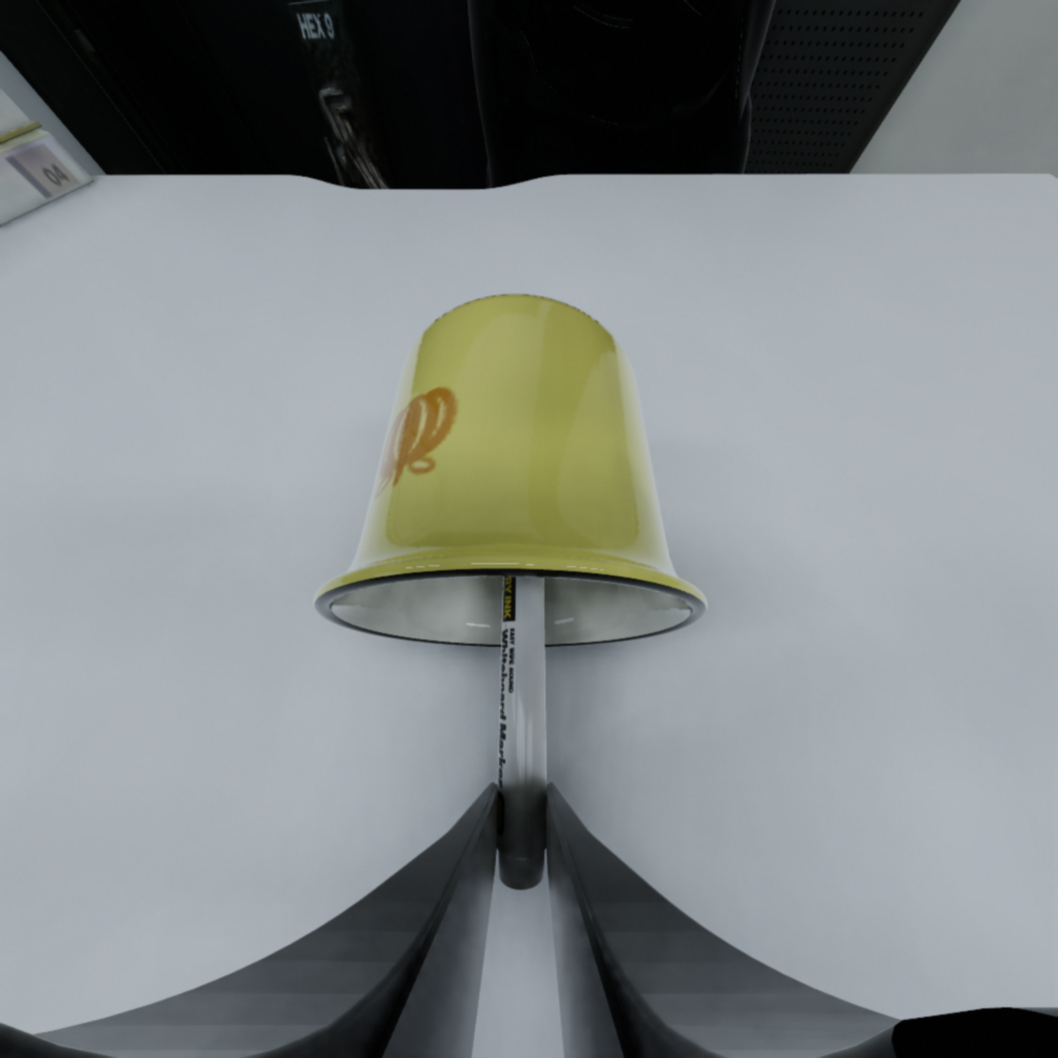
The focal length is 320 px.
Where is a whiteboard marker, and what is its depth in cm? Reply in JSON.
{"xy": [522, 609], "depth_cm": 10.6}
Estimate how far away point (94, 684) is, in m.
0.128
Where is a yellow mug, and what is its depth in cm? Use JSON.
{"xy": [553, 491], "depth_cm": 5.9}
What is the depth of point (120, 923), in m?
0.100
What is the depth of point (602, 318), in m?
0.218
